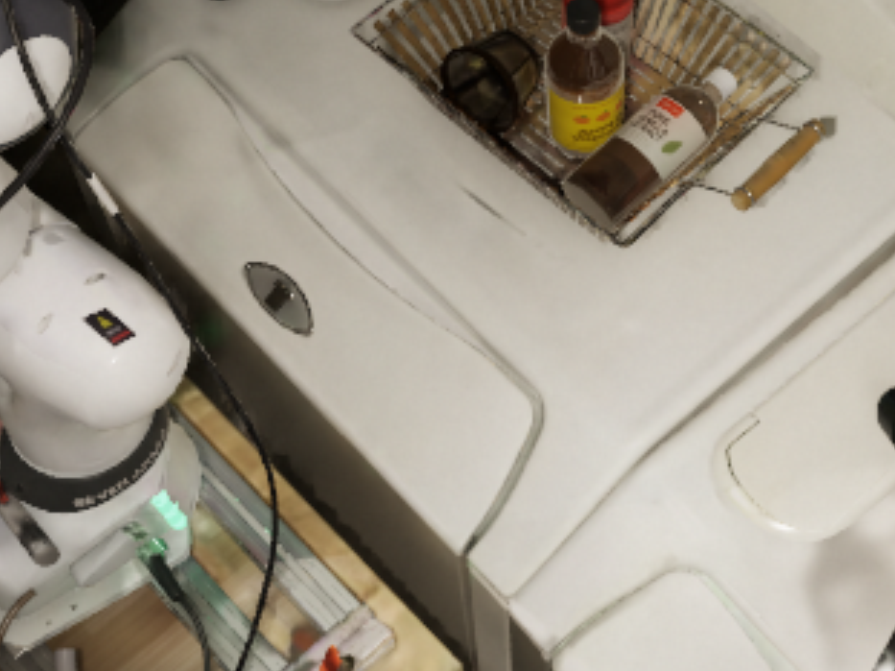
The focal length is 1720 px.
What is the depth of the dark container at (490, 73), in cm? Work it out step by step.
Physical size ≈ 7.5 cm
Endpoints: (463, 46), (523, 106)
Size in pixels = sqrt((523 - 463)^2 + (106 - 46)^2) = 85 px
Distance from the camera = focal length * physical size / size in pixels = 1720 * 7.5 / 85 = 151.8 cm
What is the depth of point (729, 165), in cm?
157.8
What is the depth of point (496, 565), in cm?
142.9
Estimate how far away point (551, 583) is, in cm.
140.3
